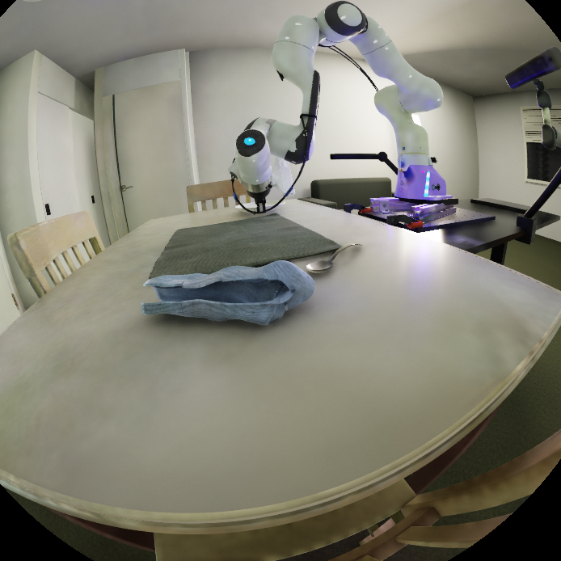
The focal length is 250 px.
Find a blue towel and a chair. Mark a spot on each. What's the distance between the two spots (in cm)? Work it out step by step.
Blue towel: pixel (280, 285), depth: about 23.7 cm
Chair: pixel (32, 256), depth: about 33.4 cm
Offset in the image plane: about 49.5 cm
Depth offset = 33.4 - 23.7 = 9.7 cm
Total distance = sqrt(offset in the image plane^2 + depth offset^2) = sqrt(49.5^2 + 9.7^2) = 50.4 cm
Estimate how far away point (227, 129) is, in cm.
240.6
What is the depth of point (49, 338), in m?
0.196
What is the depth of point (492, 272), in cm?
24.9
